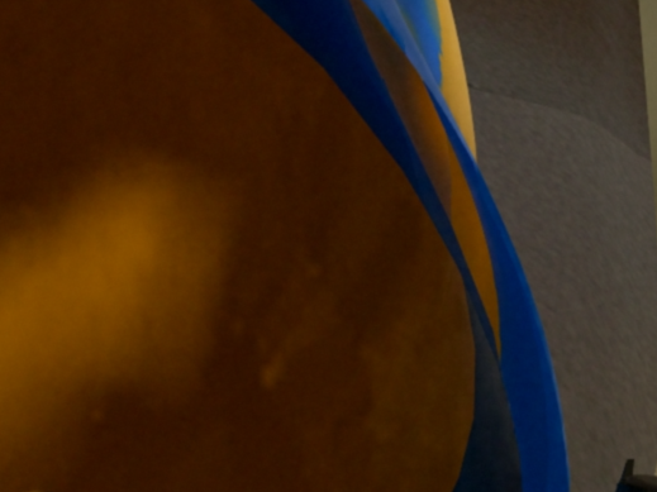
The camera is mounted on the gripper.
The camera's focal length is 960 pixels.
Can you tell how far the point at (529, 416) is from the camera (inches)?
4.3 in
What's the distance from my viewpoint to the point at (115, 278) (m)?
0.283 m
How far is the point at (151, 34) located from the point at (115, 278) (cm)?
7.2 cm
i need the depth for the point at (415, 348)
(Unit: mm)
170 mm
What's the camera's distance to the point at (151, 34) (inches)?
11.0 in
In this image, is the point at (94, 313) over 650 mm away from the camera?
no
